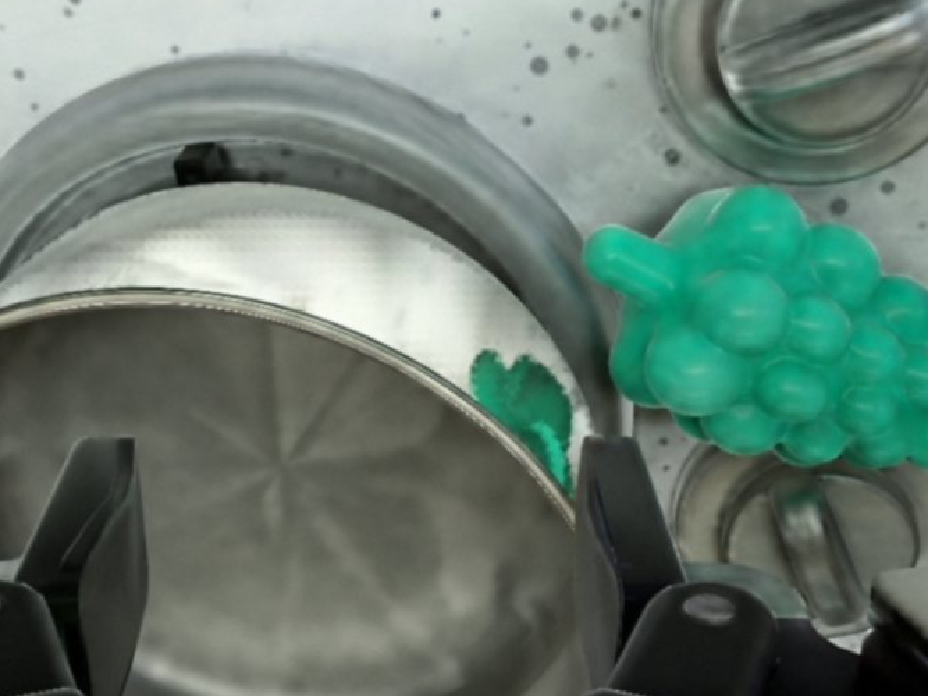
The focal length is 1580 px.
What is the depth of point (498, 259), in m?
0.273
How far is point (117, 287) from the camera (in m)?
0.209
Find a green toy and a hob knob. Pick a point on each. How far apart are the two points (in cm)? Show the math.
Green toy: pixel (777, 297), depth ≈ 24.4 cm
Hob knob: pixel (806, 32), depth ≈ 24.2 cm
Difference across the image ≈ 4.1 cm
Depth difference = 24.4 - 24.2 = 0.2 cm
Total distance = √(difference across the image² + depth difference²) = √(4.1² + 0.2²) = 4.1 cm
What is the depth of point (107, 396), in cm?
28.8
